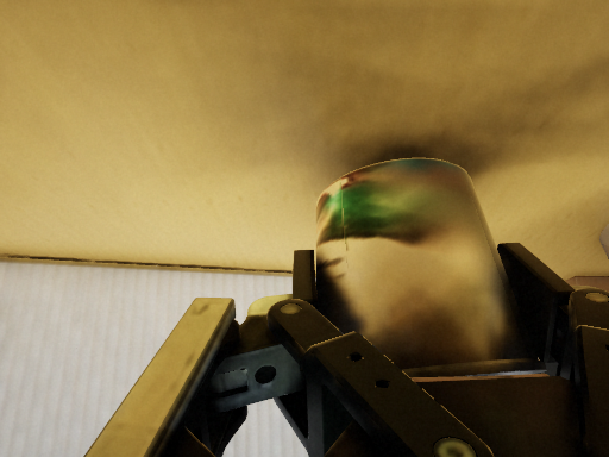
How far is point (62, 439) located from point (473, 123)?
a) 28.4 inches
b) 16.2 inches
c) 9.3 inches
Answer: c
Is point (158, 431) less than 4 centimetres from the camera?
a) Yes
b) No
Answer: b
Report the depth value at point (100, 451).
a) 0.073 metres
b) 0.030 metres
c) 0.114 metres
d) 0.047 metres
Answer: a
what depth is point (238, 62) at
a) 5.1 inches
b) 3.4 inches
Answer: a
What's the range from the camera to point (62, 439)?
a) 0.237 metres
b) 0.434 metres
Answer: a
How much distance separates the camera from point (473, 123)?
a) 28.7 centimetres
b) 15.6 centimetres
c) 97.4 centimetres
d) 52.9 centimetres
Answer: b
